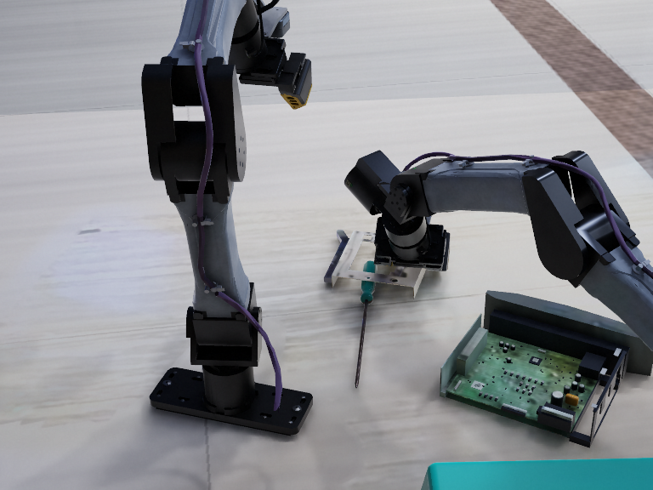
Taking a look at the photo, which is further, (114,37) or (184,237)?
(114,37)

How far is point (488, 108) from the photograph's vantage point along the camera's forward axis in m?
2.017

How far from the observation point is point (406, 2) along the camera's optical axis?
8.550ft

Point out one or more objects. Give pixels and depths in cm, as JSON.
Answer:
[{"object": "teal handled screwdriver", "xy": [367, 286], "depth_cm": 145.0}]

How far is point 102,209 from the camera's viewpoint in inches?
66.99

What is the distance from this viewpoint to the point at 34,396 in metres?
1.285

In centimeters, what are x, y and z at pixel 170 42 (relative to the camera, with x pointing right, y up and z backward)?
(-37.5, 48.7, -239.6)

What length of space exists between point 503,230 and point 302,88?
49.3 cm

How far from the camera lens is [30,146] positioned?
1.921 metres

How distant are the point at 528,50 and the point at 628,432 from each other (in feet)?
4.202

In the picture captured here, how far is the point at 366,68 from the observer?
7.278ft

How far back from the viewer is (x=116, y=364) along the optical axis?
4.389 ft

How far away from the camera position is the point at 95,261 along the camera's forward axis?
1560mm

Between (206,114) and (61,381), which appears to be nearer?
(206,114)

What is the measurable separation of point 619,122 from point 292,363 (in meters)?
0.959

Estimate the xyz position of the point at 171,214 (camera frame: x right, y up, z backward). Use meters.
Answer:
(-0.261, 0.051, -1.680)

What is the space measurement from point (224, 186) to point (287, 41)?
4.668ft

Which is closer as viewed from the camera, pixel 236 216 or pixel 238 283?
pixel 238 283
